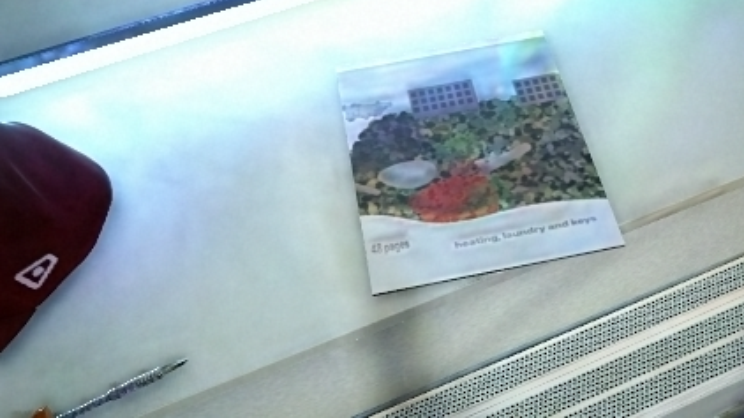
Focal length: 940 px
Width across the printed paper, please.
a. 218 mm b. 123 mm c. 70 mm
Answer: a.
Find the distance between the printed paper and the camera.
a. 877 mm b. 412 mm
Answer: a.
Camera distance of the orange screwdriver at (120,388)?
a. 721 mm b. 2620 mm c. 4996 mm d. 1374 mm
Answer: a.
